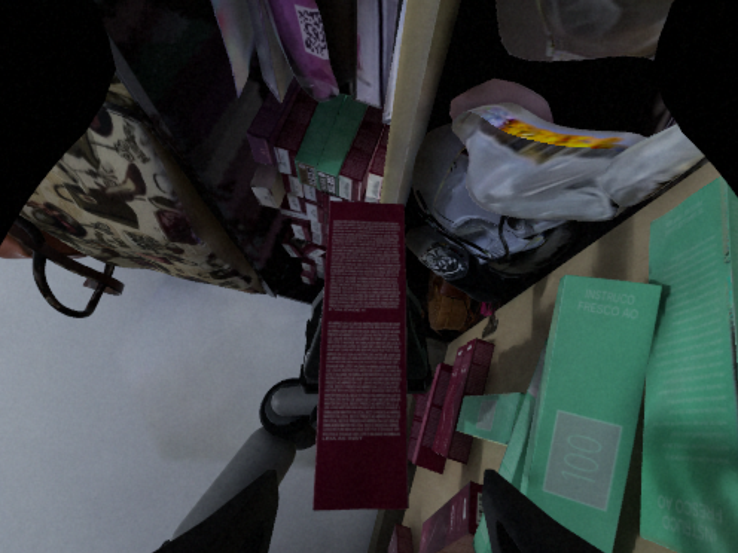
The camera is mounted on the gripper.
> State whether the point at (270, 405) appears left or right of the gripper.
left
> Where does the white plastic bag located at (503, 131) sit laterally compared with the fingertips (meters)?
0.096 to the right
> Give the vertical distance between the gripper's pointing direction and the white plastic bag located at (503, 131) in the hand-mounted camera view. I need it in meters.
0.142 up
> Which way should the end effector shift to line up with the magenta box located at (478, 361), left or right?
right
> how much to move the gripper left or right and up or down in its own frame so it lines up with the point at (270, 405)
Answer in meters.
0.119 to the left, 0.119 down
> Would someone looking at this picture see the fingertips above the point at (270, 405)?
no
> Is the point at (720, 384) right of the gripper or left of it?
right
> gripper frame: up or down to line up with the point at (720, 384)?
up
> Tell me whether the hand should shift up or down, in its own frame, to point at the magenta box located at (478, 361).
down
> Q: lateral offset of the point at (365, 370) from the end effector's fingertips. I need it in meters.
0.009 to the left
